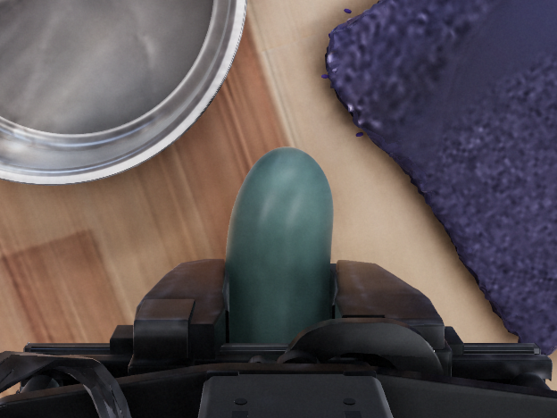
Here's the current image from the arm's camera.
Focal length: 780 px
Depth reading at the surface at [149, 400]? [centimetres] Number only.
12.4
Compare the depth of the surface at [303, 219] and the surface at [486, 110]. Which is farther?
surface at [486, 110]
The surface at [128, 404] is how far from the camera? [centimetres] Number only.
12.4
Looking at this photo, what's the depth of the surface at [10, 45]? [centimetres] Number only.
20.7
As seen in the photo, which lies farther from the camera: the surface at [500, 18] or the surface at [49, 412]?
surface at [500, 18]
